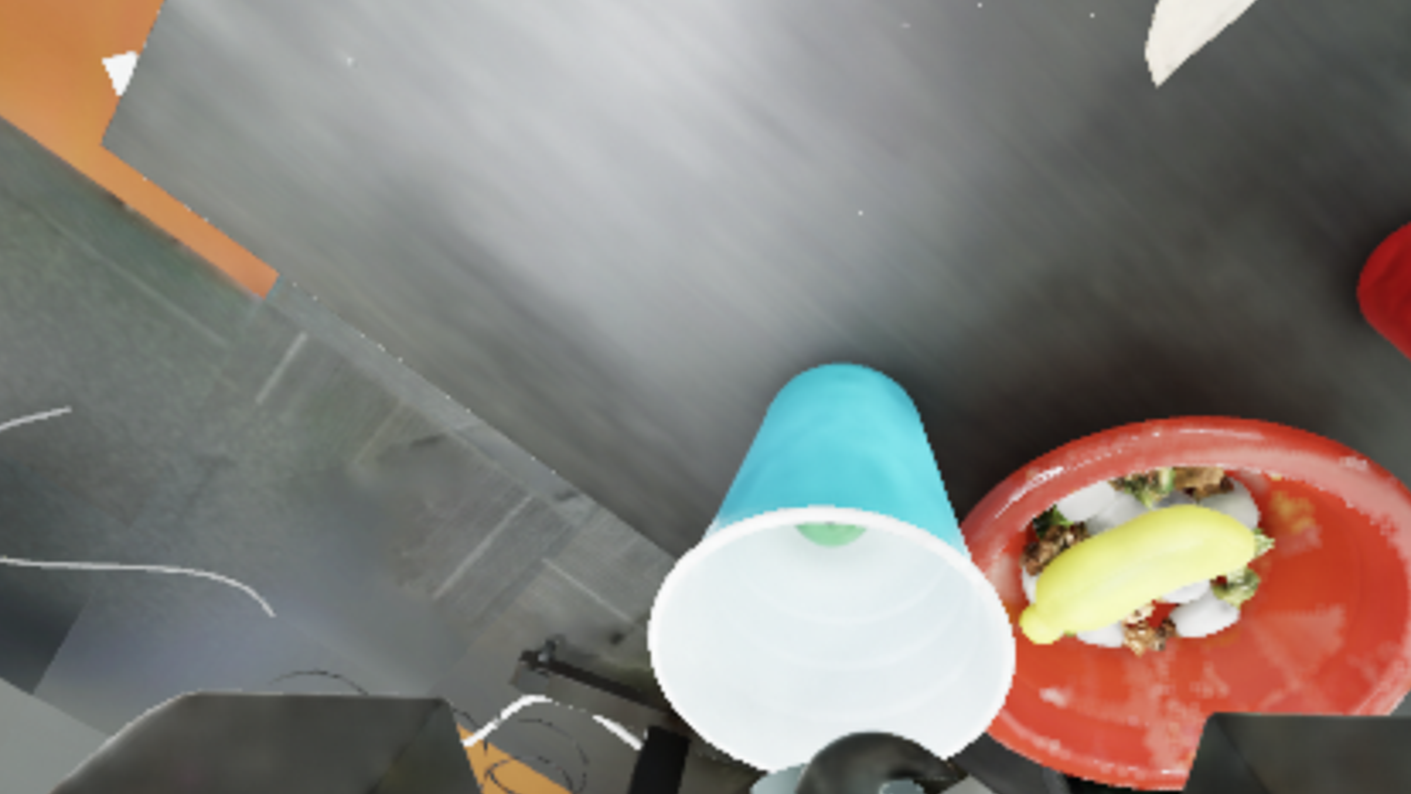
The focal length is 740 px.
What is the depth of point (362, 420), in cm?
121.5
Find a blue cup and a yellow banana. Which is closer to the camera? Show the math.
Blue cup: pixel (935, 669), depth ≈ 22.5 cm
Yellow banana: pixel (1116, 574), depth ≈ 27.3 cm
Comparison: 22.5 < 27.3
Closer to the camera: blue cup
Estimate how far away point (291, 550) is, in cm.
134.0
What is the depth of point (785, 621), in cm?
25.3
